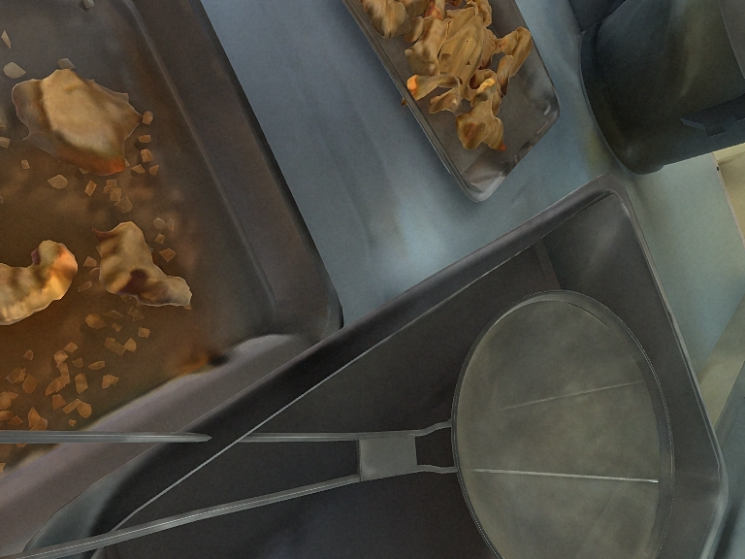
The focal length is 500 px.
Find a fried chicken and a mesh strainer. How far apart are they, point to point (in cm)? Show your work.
Fried chicken: pixel (99, 121), depth ≈ 27.0 cm
Mesh strainer: pixel (593, 467), depth ≈ 45.6 cm
Offset across the image ≈ 42.9 cm
Depth offset = 45.6 − 27.0 = 18.6 cm
Distance = √(offset across the image² + depth offset²) = √(42.9² + 18.6²) = 46.8 cm
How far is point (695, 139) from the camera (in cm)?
64.0
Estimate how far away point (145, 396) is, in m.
0.268
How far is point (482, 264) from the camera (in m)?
0.328
